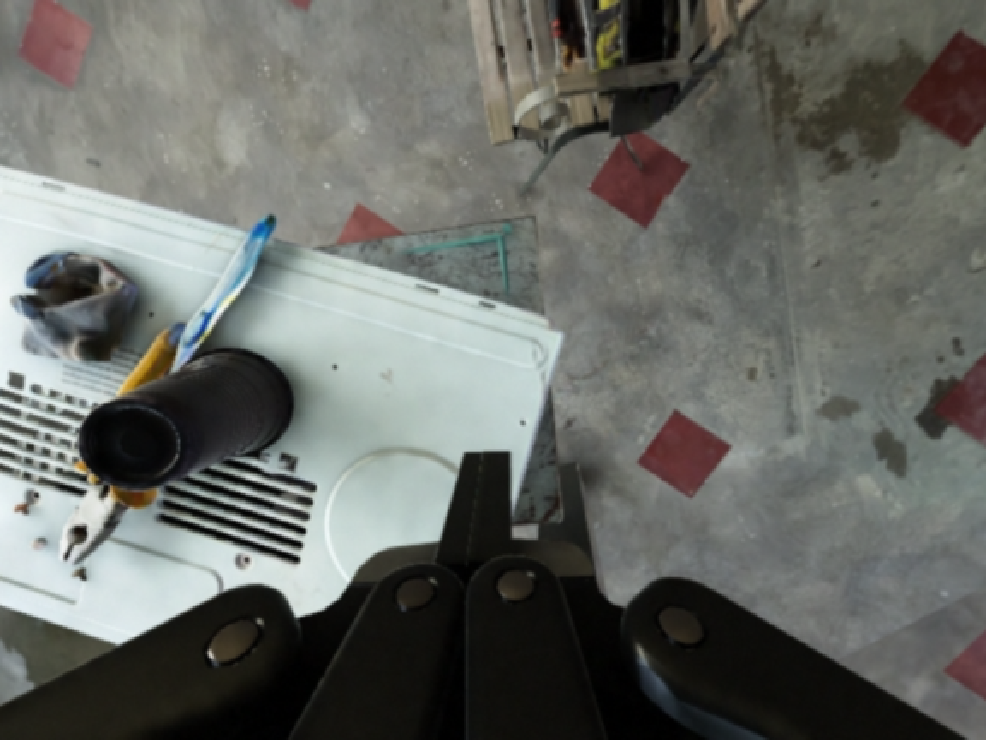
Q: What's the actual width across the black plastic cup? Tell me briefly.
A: Close to 0.058 m.
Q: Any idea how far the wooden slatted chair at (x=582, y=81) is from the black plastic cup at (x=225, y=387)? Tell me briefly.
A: Just about 0.756 m.
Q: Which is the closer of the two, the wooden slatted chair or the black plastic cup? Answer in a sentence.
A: The black plastic cup sits closer.
